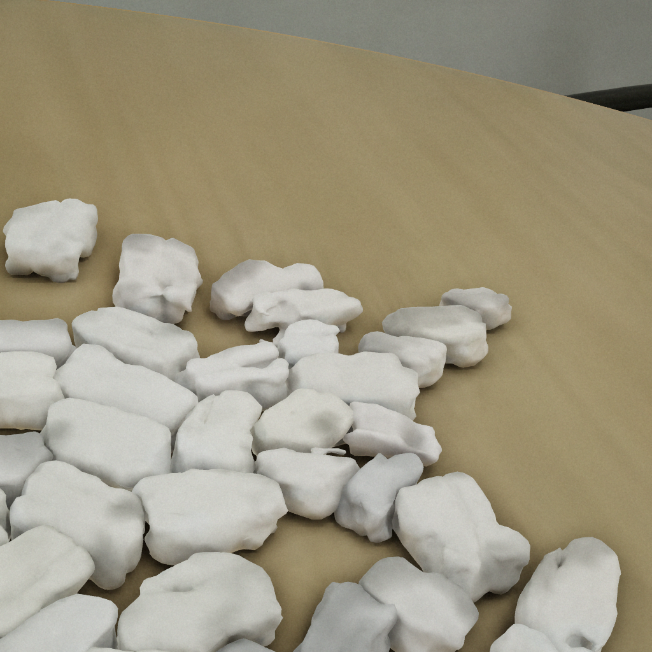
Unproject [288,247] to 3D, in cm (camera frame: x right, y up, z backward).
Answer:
(-1.0, 2.2, -24.1)

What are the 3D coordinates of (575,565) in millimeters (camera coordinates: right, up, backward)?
(41, -40, -145)

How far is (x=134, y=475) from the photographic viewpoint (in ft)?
0.49

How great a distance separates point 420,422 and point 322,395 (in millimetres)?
25

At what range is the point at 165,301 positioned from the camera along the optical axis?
197 millimetres

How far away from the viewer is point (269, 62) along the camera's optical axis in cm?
37.6

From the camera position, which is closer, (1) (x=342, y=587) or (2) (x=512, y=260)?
(1) (x=342, y=587)

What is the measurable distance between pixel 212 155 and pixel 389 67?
0.14m

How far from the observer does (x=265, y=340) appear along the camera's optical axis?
197 mm

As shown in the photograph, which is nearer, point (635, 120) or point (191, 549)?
point (191, 549)

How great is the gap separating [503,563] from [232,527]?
0.05 metres

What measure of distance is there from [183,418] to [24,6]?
298mm

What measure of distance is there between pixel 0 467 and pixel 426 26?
120.9 cm

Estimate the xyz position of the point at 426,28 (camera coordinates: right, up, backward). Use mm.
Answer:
(145, 426, -1252)

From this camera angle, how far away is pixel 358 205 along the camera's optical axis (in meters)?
0.27

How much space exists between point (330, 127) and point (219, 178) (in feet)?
0.22

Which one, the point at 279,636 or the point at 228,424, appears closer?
the point at 279,636

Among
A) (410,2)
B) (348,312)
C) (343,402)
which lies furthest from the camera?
(410,2)

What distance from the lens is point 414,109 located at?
1.159 ft

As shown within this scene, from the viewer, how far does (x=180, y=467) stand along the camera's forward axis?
0.15m

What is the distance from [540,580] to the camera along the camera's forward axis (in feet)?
0.46

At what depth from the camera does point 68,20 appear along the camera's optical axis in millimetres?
383

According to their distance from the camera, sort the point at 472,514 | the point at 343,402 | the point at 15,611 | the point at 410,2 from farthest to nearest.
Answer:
1. the point at 410,2
2. the point at 343,402
3. the point at 472,514
4. the point at 15,611
